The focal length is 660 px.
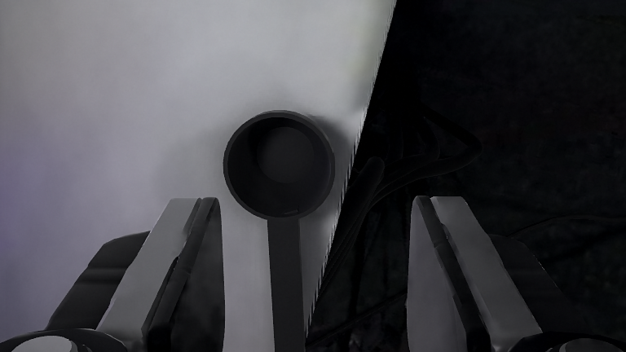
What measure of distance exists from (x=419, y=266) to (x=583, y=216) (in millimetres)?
917

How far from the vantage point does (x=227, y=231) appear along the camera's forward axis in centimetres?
16.2

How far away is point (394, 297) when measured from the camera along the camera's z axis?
980 mm

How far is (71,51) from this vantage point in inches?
6.02

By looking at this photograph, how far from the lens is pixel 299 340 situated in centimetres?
15.6

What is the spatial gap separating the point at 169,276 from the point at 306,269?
100 mm

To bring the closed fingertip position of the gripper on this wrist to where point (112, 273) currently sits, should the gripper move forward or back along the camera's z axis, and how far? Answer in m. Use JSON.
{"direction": "back", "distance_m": 0.019}

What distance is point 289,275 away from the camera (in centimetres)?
15.1

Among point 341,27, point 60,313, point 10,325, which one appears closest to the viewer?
point 60,313

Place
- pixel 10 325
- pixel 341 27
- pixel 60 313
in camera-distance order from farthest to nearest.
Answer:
pixel 10 325
pixel 341 27
pixel 60 313

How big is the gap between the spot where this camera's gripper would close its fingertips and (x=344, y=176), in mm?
67

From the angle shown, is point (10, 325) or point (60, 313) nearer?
point (60, 313)

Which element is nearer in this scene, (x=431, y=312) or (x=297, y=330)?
(x=431, y=312)

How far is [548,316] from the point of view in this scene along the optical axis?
6.4 cm

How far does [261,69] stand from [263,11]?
13 millimetres

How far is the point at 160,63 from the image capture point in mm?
152

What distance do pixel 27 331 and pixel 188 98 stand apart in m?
0.077

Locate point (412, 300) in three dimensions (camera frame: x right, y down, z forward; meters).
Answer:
(0.013, 0.017, 0.089)

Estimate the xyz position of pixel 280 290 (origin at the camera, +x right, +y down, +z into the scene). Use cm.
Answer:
(-0.7, 2.6, 15.3)

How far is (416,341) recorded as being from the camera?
0.083m

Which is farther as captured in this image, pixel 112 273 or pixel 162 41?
pixel 162 41

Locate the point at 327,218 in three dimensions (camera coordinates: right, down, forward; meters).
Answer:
(0.003, 0.010, 0.159)

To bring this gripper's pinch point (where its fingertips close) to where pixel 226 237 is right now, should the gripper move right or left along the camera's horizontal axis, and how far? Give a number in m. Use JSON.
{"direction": "left", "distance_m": 0.021}

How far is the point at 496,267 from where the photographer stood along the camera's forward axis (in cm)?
6.5

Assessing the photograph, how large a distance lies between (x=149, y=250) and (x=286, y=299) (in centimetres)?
8.7

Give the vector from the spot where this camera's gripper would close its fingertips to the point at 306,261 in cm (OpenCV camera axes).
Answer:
(-0.2, 0.9, 7.1)
